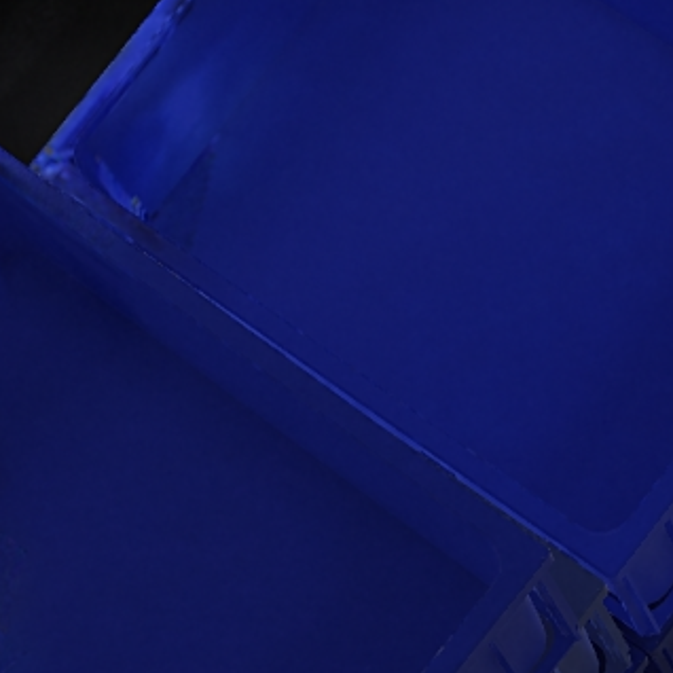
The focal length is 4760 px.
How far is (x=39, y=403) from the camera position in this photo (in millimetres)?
2938

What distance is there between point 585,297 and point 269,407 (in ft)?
0.986

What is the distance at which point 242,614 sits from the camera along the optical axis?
2864 mm

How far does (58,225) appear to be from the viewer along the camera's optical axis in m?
2.814

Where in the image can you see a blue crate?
(206, 631)

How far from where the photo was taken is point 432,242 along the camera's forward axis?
10.143 ft

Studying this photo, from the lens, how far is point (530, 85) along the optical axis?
10.215ft

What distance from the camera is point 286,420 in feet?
9.310

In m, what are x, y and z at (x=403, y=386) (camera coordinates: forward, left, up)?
(3.063, -0.043, -0.032)

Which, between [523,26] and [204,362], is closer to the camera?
[204,362]

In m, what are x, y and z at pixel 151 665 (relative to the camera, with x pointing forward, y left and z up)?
(2.866, 0.111, -0.198)

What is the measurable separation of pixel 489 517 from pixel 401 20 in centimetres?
55.9

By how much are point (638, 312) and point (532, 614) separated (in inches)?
13.31

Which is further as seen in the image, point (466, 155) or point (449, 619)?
point (466, 155)

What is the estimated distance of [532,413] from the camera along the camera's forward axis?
3.038m

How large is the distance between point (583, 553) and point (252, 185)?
1.391ft

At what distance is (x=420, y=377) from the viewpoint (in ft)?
10.048
